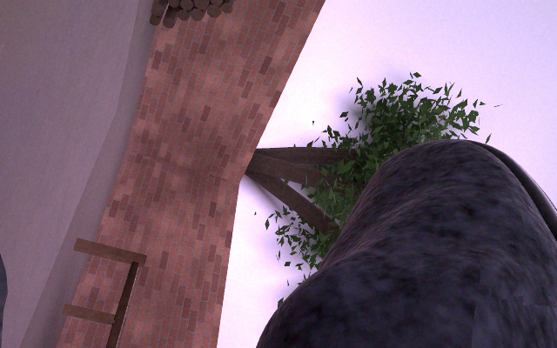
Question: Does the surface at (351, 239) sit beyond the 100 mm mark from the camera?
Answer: yes

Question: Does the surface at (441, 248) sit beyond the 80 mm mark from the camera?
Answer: yes

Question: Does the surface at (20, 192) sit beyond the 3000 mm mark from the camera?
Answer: no

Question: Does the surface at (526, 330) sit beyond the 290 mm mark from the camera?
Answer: no

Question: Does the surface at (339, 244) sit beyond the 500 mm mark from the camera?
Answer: no

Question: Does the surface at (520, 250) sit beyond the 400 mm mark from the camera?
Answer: no

